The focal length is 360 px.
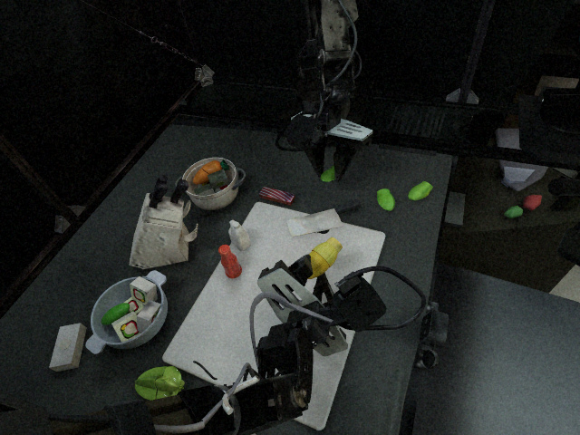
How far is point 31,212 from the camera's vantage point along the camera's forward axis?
0.71 m

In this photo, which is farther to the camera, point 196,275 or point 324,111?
point 196,275

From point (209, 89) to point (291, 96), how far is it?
0.26 meters

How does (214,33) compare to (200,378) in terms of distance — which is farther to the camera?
(214,33)

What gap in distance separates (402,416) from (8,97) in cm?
82.1

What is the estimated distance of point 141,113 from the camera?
0.94 m

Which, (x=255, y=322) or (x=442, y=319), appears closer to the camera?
(x=442, y=319)

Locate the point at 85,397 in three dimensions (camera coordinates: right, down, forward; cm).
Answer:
(-31.8, 28.0, 56.5)

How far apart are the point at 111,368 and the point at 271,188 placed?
44.3 cm

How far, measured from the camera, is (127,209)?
2.681ft

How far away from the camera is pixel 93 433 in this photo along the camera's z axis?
212mm

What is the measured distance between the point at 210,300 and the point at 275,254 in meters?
0.14

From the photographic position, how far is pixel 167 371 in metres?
0.54

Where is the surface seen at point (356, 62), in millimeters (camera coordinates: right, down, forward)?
(189, -440, 1027)

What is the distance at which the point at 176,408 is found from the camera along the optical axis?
27.4cm

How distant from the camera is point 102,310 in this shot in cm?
61.9

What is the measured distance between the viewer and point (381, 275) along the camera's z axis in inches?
25.27
